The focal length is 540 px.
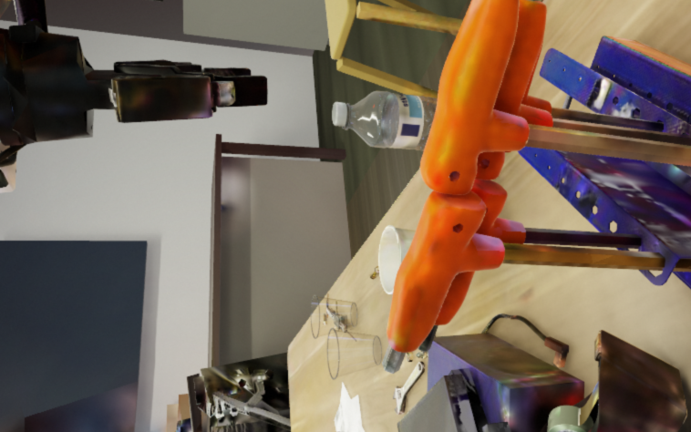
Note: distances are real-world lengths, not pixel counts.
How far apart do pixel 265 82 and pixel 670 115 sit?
27.2cm

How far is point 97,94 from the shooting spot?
1.204ft

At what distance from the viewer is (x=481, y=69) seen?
21.6 centimetres

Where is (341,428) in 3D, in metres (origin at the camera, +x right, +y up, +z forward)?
(-0.007, -0.508, 1.323)

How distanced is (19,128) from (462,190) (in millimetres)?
292

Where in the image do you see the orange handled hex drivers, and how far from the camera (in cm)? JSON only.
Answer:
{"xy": [482, 23], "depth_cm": 20.9}

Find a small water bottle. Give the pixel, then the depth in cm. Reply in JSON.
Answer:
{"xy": [390, 117], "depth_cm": 58.1}

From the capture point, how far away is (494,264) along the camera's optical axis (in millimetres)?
270

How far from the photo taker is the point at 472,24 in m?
0.212

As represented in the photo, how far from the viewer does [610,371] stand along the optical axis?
14.56 inches

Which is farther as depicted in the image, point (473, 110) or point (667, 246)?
point (667, 246)

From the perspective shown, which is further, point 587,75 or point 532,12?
point 587,75

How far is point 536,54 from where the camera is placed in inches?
9.38

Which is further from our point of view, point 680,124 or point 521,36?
point 680,124

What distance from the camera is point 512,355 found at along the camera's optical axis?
0.568 metres

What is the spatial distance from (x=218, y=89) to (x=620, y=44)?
307mm

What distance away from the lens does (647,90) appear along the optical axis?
0.377 m

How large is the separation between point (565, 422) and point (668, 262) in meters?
0.177

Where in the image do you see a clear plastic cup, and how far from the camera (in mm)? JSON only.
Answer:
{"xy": [324, 318], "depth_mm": 1178}

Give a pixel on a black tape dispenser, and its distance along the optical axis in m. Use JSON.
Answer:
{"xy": [634, 412], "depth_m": 0.372}

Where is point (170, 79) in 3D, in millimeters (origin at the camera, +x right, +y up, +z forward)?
(-110, 87, 351)
